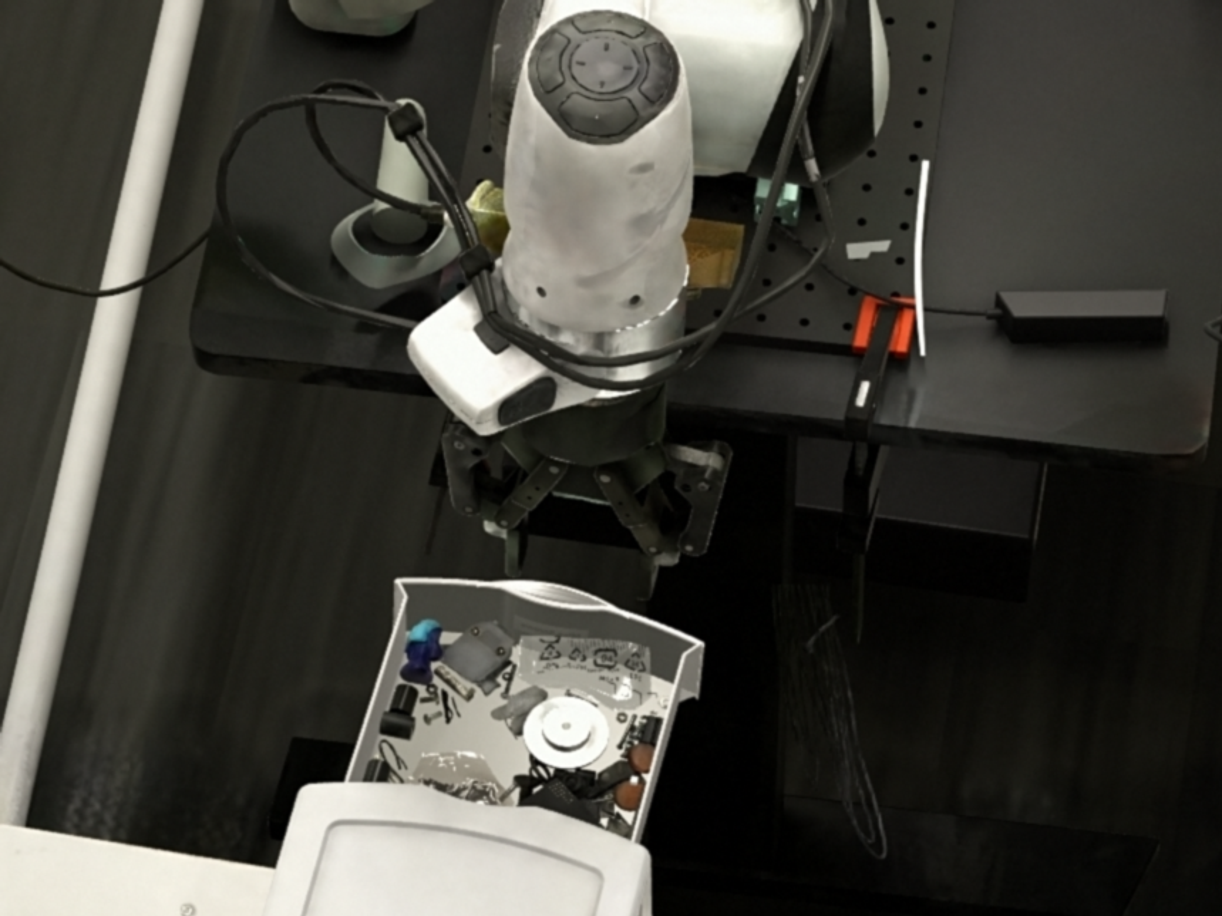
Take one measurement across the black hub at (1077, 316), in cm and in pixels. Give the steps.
Actual span ≈ 9.4 cm
Edges: (1004, 317), (1166, 315)
Span in pixels = √((1166 − 1004)² + (317 − 315)²) = 162 px
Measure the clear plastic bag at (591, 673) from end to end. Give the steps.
Actual span ≈ 7.1 cm
Edges: (516, 668), (651, 677)
Span in pixels = √((651 − 516)² + (677 − 668)²) = 135 px
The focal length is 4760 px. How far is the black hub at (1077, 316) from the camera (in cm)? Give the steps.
Distance = focal length × actual span / span in pixels = 4760 × 9.4 / 162 = 276.2 cm
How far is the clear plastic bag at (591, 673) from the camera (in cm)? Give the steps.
Distance = focal length × actual span / span in pixels = 4760 × 7.1 / 135 = 250.3 cm
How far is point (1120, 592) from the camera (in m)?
3.626
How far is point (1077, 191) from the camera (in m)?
2.849
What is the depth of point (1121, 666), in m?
3.591
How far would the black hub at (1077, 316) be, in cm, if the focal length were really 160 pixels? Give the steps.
Distance = focal length × actual span / span in pixels = 160 × 9.4 / 162 = 9.3 cm
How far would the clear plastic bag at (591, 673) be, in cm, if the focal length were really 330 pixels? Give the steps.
Distance = focal length × actual span / span in pixels = 330 × 7.1 / 135 = 17.4 cm
